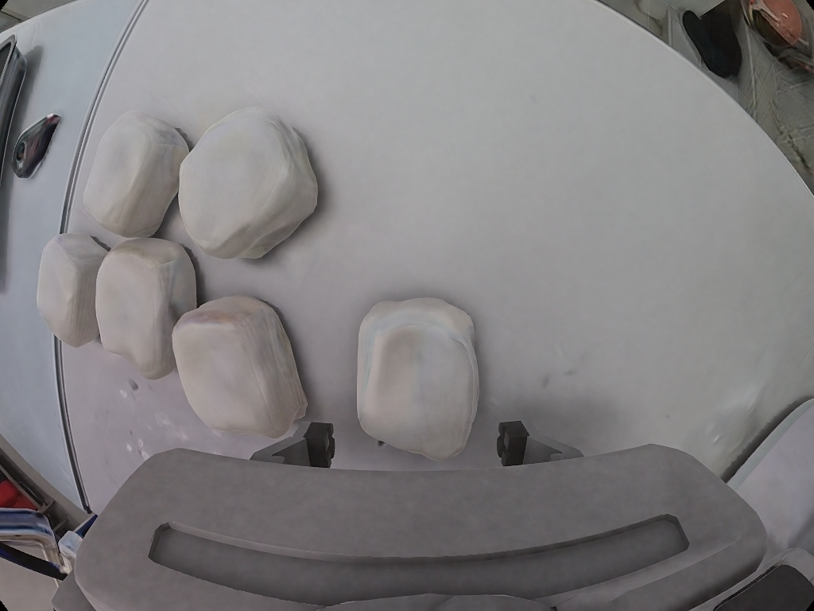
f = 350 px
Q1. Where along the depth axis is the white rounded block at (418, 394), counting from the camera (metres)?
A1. I'd estimate 0.190 metres.

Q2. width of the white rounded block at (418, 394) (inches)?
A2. Something like 2.6 inches.

